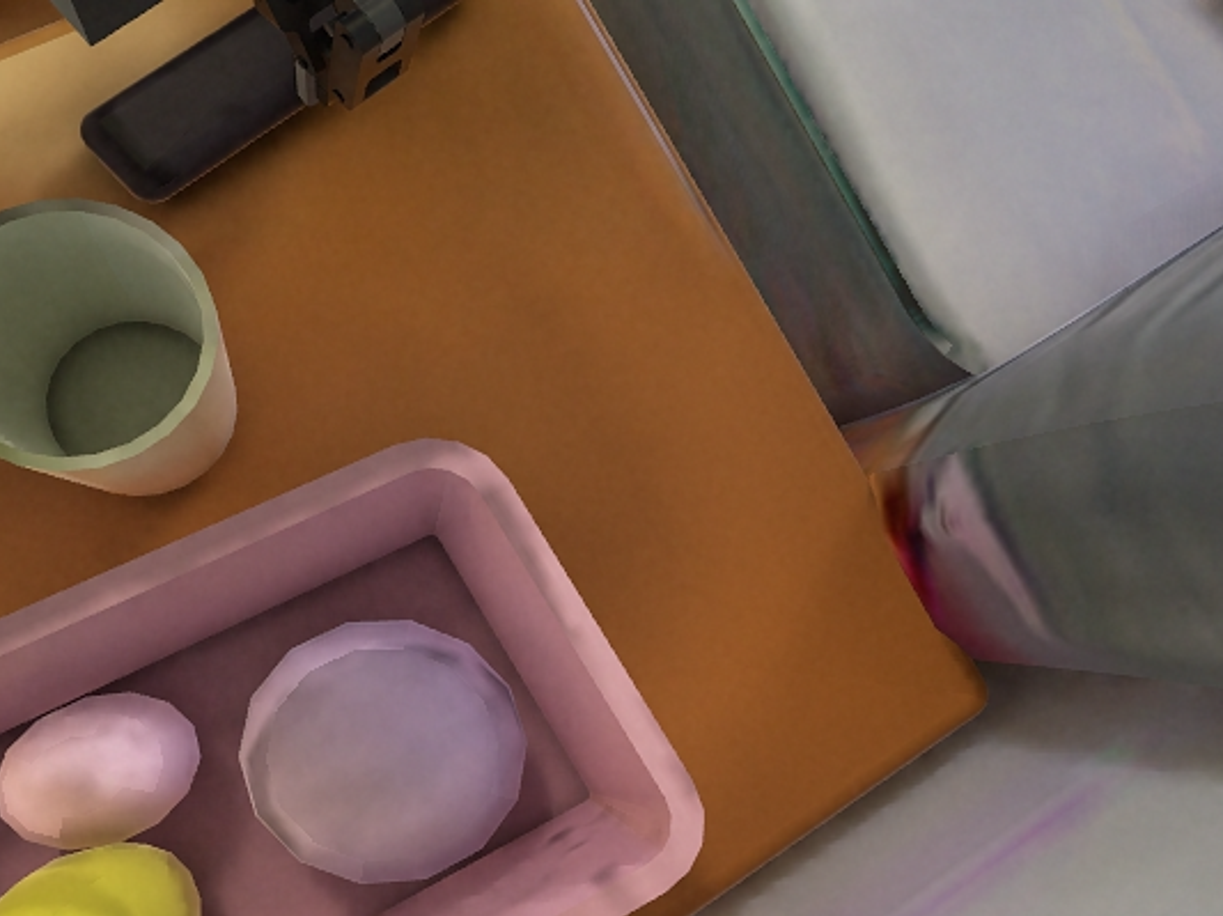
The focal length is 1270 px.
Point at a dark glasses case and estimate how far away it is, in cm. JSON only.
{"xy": [246, 63], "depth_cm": 46.5}
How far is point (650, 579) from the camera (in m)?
0.493
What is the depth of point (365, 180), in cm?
48.9
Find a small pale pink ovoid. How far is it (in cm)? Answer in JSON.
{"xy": [125, 772], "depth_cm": 37.4}
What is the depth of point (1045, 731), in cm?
50.9
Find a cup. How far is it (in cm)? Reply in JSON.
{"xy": [120, 308], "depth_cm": 43.7}
